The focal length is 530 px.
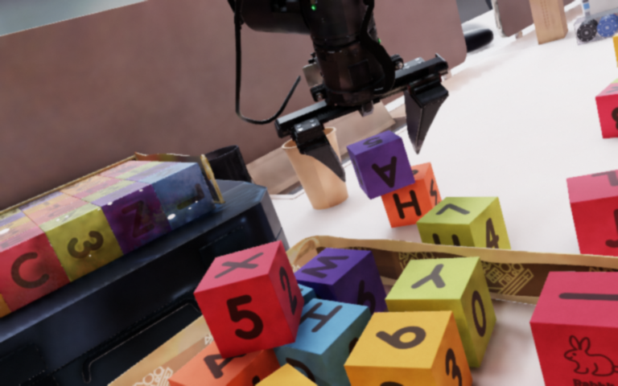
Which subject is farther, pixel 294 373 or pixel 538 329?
pixel 294 373

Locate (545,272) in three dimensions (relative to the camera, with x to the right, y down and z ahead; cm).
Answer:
(15.5, 5.2, 34.8)

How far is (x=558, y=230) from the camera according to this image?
17.90 inches

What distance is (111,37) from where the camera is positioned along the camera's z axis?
0.766 meters

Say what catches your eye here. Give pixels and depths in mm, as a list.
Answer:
- purple block (377,164): 533 mm
- red block (265,305): 324 mm

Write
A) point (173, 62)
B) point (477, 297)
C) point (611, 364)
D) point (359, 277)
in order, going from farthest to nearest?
point (173, 62) > point (359, 277) > point (477, 297) > point (611, 364)

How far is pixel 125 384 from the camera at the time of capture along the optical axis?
37.3 cm

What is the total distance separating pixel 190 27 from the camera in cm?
85.0

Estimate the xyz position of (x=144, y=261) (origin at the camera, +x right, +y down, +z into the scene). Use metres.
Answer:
(-0.146, 0.061, 0.472)

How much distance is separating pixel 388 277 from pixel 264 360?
158 mm

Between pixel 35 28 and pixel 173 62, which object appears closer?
pixel 35 28

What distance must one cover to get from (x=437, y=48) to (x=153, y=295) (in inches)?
40.93

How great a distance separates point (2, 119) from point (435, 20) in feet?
3.235

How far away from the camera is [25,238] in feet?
1.481

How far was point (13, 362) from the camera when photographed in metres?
0.408

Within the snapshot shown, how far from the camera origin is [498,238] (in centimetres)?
43.7

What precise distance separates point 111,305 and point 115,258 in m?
0.048

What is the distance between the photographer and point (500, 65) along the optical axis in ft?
4.140
